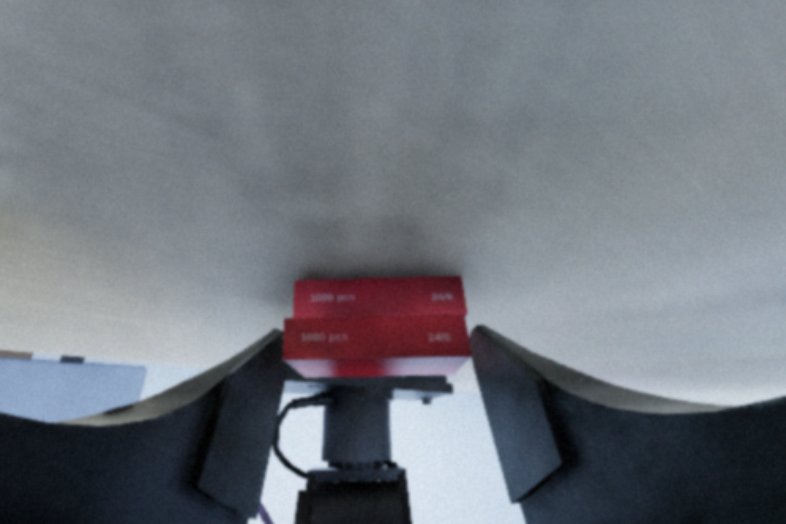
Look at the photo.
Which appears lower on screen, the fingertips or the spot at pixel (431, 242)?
The fingertips.
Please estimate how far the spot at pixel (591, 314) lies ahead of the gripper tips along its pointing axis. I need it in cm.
2.7 centimetres.
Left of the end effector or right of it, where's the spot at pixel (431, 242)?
Right.
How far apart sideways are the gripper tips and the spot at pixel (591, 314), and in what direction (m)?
0.119 metres right.
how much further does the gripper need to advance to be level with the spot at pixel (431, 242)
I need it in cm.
0.5 centimetres.
